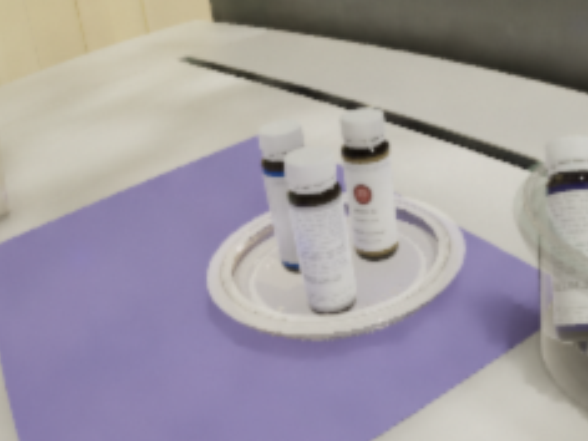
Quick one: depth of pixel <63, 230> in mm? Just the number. 448
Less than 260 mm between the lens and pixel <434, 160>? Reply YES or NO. NO
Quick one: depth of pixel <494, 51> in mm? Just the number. 652
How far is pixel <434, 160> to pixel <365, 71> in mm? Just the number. 266
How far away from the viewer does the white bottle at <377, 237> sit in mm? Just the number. 323
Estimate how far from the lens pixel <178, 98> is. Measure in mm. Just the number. 708
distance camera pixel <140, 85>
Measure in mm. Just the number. 803
